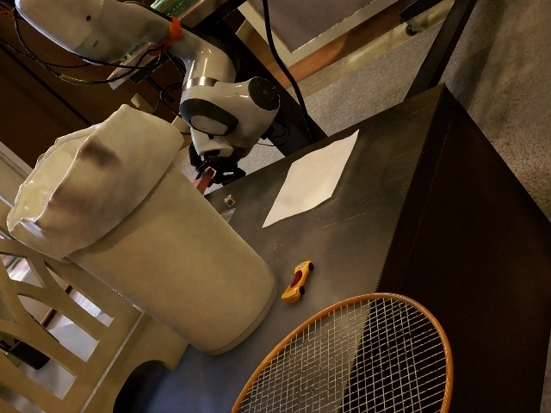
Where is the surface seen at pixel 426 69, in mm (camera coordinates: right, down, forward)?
(434, -394, 1890)

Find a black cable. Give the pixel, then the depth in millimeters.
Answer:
[297,92], 1263 millimeters

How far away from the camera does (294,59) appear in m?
3.290

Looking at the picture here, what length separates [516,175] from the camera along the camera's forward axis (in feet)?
4.646

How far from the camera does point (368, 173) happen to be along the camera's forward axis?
99.8 cm

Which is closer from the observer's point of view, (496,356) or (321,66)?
(496,356)

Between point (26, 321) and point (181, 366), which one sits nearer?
point (26, 321)

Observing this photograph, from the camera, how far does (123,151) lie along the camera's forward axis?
762 millimetres

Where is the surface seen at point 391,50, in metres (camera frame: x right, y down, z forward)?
(0.438, -0.591, 2.494)

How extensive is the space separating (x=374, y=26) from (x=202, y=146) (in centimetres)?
178.4

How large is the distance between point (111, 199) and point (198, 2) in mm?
647

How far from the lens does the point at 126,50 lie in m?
1.110

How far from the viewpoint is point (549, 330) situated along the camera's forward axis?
1.053 metres

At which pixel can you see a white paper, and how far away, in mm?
[304, 181], 1137 mm

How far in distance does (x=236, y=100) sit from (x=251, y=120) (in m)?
0.049

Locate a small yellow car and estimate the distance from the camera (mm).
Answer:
(301, 275), 896 mm

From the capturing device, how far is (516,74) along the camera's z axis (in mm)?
1720

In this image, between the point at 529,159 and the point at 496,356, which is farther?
the point at 529,159

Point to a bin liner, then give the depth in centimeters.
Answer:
[77, 176], 73.7 centimeters

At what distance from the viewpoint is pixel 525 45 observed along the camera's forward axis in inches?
70.83

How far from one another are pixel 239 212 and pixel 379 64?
1420 mm
